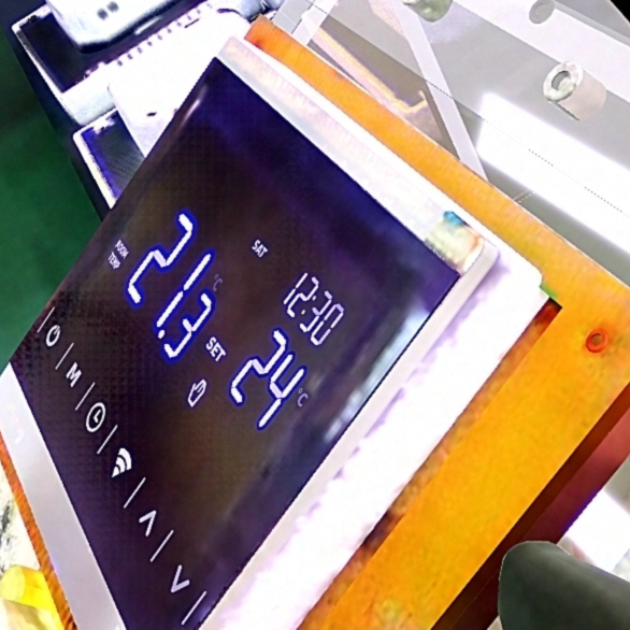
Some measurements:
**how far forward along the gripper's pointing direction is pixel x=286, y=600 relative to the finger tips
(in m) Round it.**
0.05

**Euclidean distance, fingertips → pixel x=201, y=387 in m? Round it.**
0.08

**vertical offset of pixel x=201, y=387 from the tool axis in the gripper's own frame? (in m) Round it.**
down by 0.03

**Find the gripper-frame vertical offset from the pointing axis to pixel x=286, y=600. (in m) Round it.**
down by 0.05

